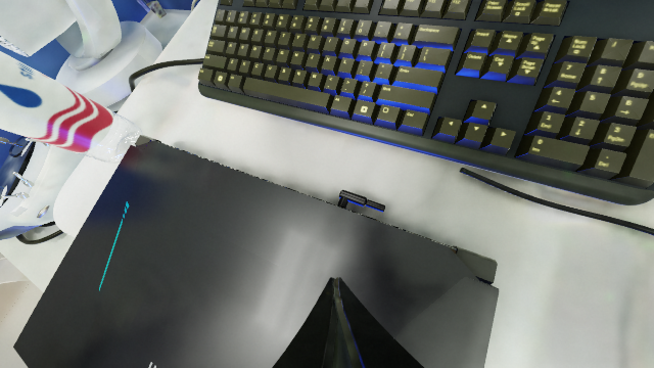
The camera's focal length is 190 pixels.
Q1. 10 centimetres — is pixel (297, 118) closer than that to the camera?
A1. No

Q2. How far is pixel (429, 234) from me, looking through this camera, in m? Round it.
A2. Approx. 0.16 metres

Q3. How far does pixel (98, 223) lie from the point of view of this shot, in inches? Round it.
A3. Approx. 8 inches

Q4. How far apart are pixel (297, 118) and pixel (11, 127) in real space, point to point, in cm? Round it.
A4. Approx. 26 centimetres

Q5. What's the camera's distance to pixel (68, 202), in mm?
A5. Approx. 253 millimetres

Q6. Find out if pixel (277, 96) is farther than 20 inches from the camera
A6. No

